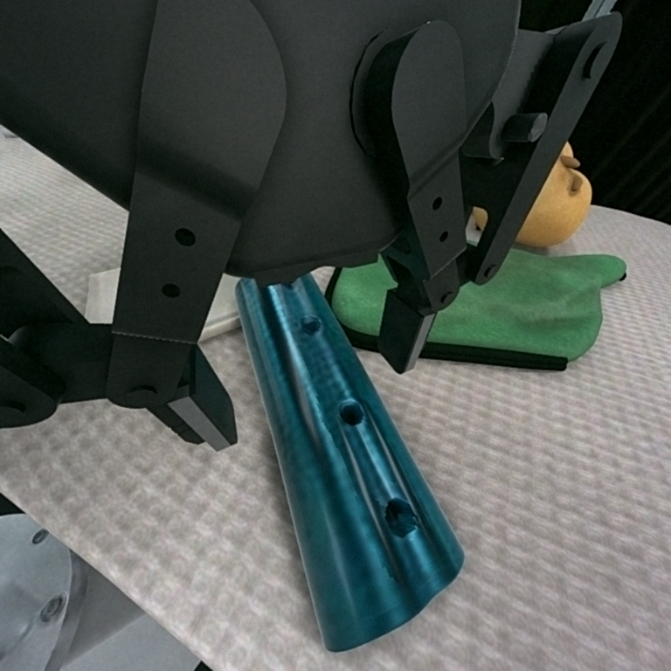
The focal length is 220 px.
The distance between the lens and the teal long block located at (383, 562) is 3 inches.
Seen from the camera, the point at (590, 291) lies at a depth of 7 inches.
The point at (279, 447) has a depth from the camera of 4 inches.
Measured from the camera, the farther of the point at (566, 297) and the point at (128, 283) is the point at (566, 297).
The direct distance between the teal long block located at (383, 562) and the point at (279, 447) works out to 2 inches.
Looking at the point at (489, 301) and the point at (414, 292), what sits nearer the lens is the point at (414, 292).
